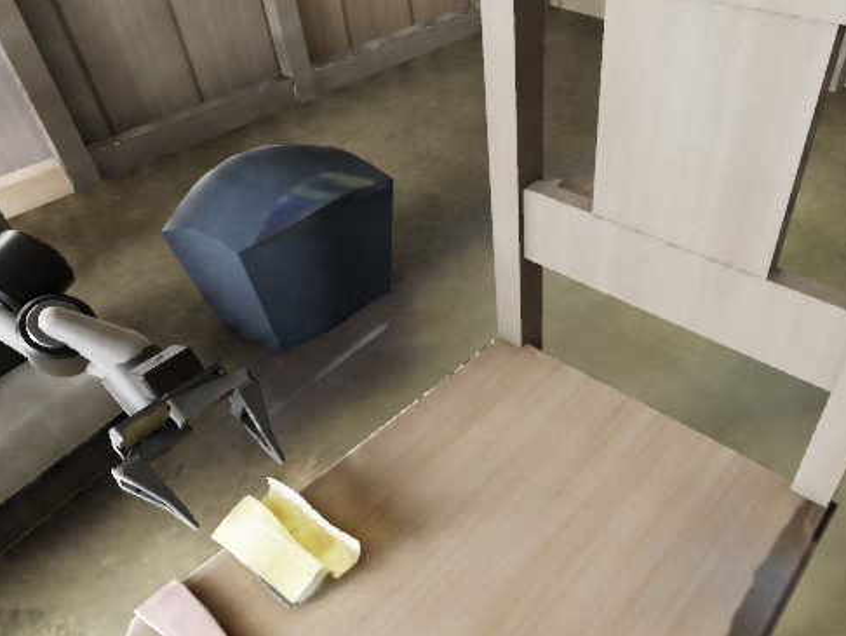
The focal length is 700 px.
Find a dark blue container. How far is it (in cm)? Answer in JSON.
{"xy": [268, 263], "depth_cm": 128.1}
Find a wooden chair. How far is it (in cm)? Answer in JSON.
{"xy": [641, 615], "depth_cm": 53.9}
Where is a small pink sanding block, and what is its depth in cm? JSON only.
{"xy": [187, 622], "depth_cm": 53.9}
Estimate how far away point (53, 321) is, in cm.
55.0
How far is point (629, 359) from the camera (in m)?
1.39
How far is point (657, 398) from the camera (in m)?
1.31
